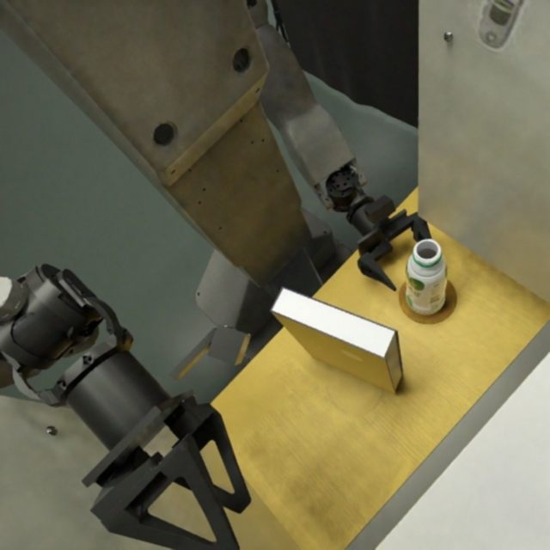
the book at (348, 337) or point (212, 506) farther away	book at (348, 337)
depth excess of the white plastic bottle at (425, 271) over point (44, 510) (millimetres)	353
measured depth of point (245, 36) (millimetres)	449
